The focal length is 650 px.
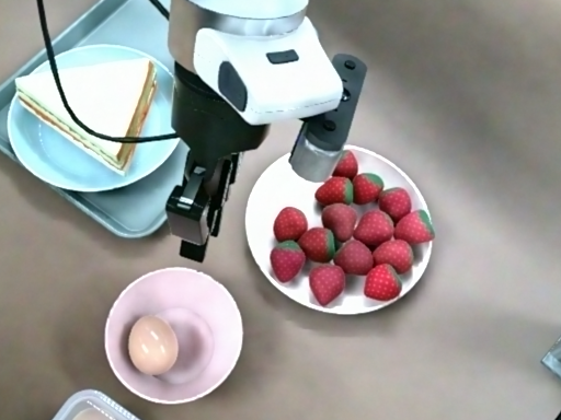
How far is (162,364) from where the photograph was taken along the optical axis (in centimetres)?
55.5

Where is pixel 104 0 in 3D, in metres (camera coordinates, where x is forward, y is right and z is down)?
(0.752, -0.210, -0.250)

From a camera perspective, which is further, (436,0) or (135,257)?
(436,0)

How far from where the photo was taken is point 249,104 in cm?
37.2

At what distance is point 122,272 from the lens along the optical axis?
627 millimetres

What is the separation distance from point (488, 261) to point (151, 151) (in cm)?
36.2

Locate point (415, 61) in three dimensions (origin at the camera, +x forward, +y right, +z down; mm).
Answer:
(773, 160, -176)

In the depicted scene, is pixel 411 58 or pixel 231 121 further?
pixel 411 58

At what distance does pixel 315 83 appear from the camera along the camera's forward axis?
38.5 cm

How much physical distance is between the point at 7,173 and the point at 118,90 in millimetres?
152

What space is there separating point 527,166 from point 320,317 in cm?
29.0

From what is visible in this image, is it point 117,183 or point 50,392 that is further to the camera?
point 117,183

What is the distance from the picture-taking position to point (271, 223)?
2.162ft

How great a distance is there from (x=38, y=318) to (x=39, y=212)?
11.2cm

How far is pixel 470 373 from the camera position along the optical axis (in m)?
0.61

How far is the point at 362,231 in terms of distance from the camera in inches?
25.06

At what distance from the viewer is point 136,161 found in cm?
67.1
